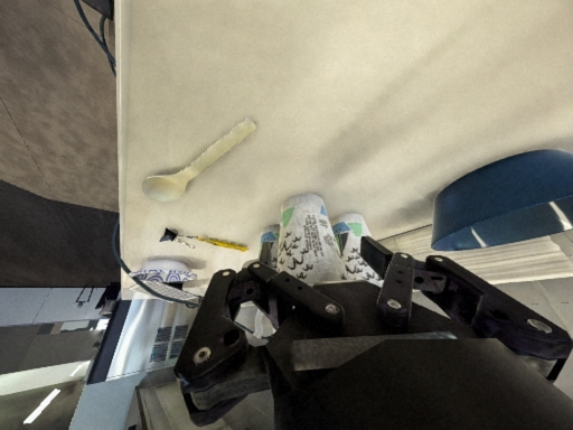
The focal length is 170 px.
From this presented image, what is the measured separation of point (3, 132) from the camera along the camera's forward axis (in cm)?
95.4

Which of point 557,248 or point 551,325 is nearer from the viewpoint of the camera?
point 551,325

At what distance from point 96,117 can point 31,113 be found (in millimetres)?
303

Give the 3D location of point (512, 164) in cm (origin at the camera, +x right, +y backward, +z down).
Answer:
(23.4, -17.3, -5.3)

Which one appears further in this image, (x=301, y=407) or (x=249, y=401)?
(x=249, y=401)

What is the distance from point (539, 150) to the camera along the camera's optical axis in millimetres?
172

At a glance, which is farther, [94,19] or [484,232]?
[94,19]

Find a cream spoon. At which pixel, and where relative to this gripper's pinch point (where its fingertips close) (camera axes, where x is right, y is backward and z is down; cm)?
[169,190], offset (-16.0, -1.8, -5.4)

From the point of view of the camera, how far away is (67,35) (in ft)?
2.133

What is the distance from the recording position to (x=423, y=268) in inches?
4.24

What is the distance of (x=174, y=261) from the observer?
16.74 inches

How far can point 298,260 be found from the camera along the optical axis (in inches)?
6.62

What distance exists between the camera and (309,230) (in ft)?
0.605

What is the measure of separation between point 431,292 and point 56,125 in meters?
1.719

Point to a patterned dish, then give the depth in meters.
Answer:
(171,269), 0.406 meters

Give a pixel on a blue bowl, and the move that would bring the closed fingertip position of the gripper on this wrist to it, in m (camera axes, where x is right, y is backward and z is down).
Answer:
(523, 199), offset (0.183, 0.022, -0.040)

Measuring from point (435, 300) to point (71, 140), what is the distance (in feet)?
5.792

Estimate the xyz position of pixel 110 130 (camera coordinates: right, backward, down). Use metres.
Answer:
(-1.044, -0.986, -0.501)

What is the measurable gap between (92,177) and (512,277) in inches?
85.32

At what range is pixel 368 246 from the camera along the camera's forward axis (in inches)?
5.68
